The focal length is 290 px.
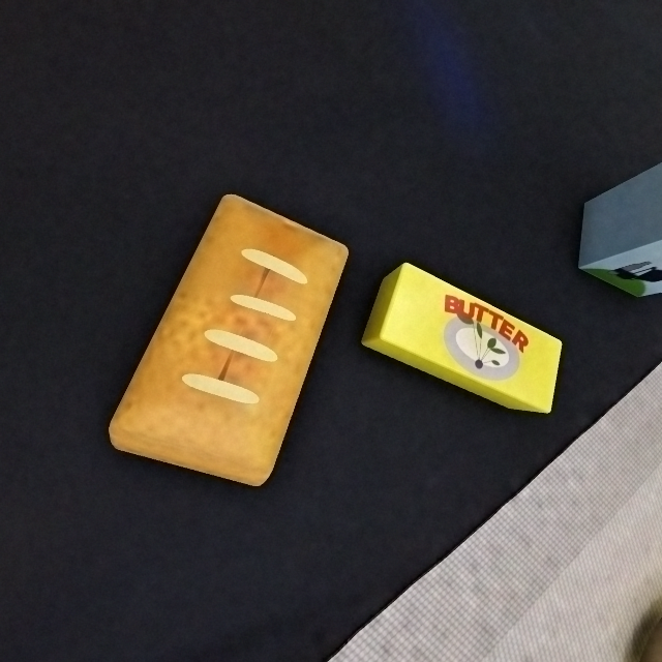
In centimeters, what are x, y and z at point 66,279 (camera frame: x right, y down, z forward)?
(-9.5, -1.8, 10.2)

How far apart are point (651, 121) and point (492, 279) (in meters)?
0.21

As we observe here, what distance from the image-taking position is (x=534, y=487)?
0.14m

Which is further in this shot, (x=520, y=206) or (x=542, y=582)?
(x=520, y=206)

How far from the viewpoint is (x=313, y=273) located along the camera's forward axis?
95mm

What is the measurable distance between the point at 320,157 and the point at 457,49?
0.12 m

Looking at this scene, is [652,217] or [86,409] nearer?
[86,409]

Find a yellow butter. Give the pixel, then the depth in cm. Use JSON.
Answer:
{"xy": [407, 306], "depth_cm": 11.2}

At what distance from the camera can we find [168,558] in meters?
0.10

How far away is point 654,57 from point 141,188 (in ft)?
1.29

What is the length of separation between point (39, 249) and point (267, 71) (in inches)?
4.92

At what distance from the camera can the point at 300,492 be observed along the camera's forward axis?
11.2 centimetres

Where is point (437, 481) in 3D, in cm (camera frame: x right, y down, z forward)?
(4.7, 6.7, 12.7)

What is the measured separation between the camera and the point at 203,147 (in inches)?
4.83

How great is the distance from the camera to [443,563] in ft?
0.39

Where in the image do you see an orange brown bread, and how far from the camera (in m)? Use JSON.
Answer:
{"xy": [264, 300], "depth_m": 0.087}

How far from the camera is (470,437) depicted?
0.13 m

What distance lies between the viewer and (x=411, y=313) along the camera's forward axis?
11.2 cm

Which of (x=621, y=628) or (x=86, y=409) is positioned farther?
(x=621, y=628)
